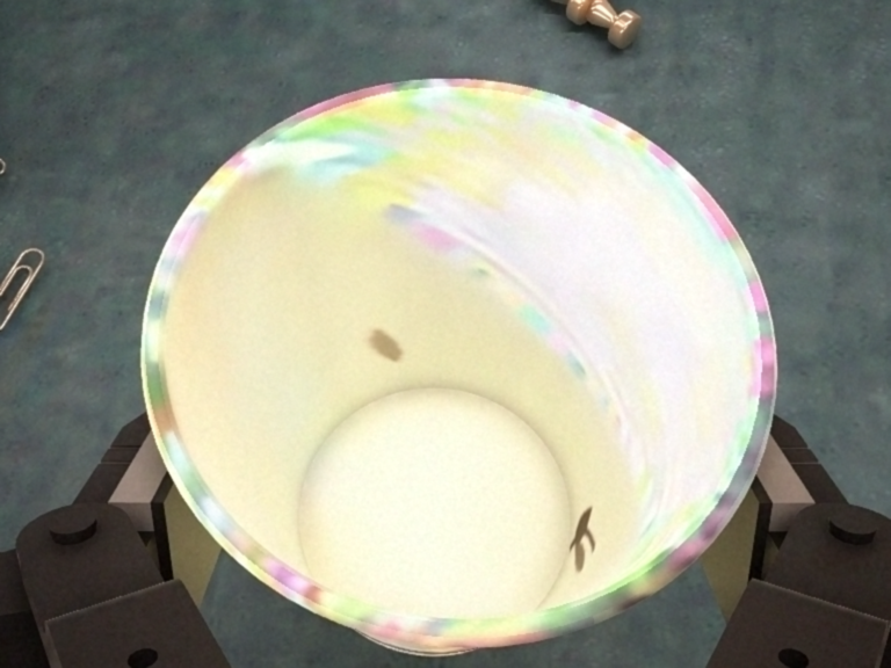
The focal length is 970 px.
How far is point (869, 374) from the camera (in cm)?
25.9
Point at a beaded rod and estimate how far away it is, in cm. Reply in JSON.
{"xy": [622, 24], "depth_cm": 30.3}
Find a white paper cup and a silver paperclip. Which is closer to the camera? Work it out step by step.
White paper cup: pixel (413, 452), depth ≈ 19.6 cm
Silver paperclip: pixel (31, 277), depth ≈ 27.9 cm
Comparison: 19.6 < 27.9
Closer: white paper cup
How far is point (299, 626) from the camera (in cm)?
23.5
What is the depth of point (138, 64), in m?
0.318
